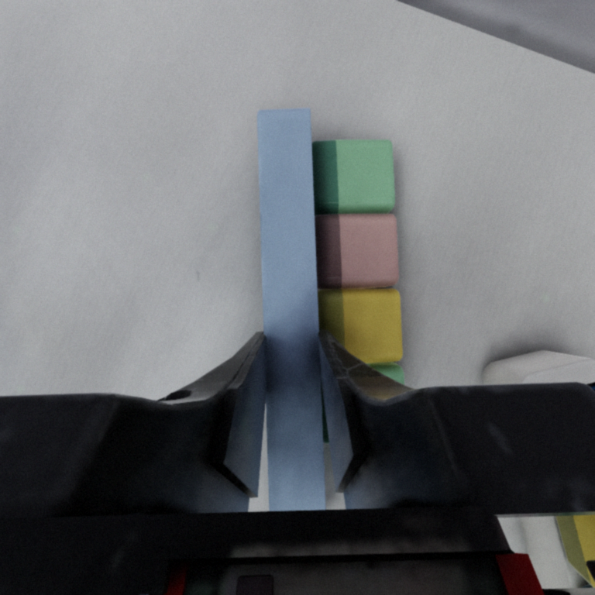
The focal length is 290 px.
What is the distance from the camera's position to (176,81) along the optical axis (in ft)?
0.62

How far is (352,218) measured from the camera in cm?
15.5

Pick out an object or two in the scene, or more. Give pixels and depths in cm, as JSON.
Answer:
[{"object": "long blue power strip", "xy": [297, 464], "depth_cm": 13.5}]

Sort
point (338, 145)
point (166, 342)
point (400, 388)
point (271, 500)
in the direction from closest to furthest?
point (400, 388), point (271, 500), point (338, 145), point (166, 342)

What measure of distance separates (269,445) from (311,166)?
0.448ft

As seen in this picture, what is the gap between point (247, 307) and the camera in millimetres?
183

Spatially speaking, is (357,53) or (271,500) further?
(357,53)

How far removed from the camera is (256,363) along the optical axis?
10.7cm

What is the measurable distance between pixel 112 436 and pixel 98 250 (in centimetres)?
19.3

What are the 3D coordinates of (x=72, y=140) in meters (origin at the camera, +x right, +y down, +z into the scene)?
(-0.148, -0.103, 0.188)

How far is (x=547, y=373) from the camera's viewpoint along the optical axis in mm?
149

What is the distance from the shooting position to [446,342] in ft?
0.59

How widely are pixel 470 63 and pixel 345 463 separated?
9.84 inches

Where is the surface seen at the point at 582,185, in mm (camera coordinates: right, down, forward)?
(185, -73, 185)

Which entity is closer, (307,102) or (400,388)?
(400,388)

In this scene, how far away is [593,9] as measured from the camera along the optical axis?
19.2 cm

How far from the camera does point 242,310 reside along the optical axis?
0.600 feet

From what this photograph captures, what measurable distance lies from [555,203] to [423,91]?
4.44 inches
